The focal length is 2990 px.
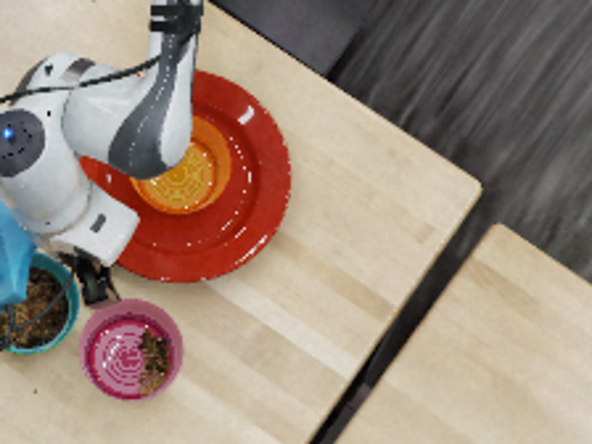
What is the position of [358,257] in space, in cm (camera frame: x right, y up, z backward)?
(7.2, -4.1, -345.2)

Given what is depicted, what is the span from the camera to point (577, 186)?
450.7 centimetres

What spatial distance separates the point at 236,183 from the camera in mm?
3458

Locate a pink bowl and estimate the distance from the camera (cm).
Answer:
(120, 326), 339.8 cm

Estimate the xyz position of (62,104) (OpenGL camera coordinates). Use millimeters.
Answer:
(-239, 120, -3048)

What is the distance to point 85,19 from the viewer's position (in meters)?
3.501

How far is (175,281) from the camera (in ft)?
11.135

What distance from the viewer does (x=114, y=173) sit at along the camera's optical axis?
3447 mm

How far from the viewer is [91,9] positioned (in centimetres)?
350.6

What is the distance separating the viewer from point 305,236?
3.453 metres

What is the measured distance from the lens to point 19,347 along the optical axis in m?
3.360
